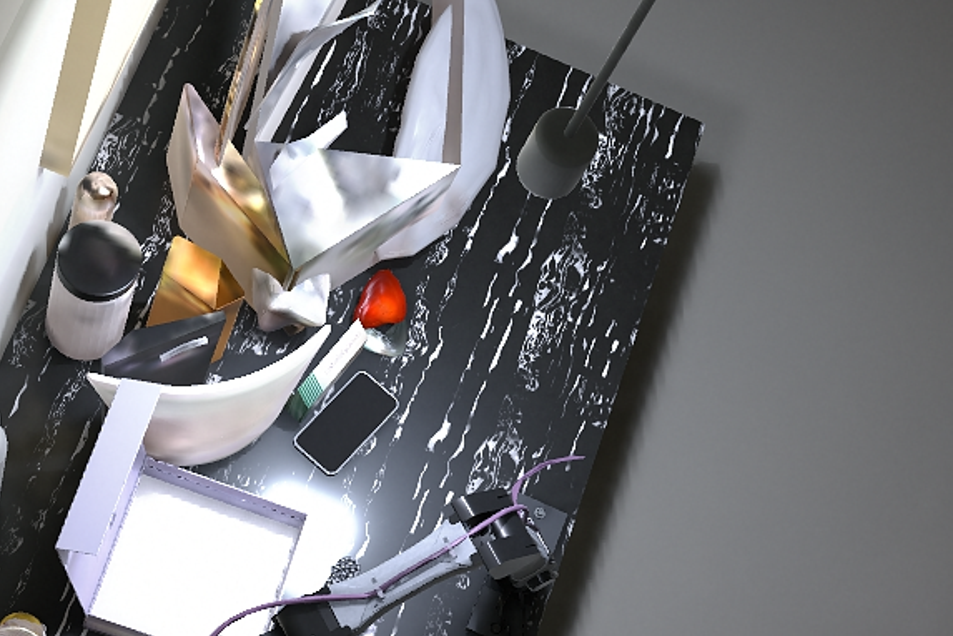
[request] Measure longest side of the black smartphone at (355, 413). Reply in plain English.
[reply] Along its longest axis, the black smartphone at (355, 413) measures 0.15 m.
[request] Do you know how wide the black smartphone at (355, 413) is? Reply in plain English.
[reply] From the image, the width of the black smartphone at (355, 413) is estimated at 0.07 m.
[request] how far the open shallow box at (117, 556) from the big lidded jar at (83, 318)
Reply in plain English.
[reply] The big lidded jar at (83, 318) lies at a distance from the open shallow box at (117, 556) of about 0.31 m.
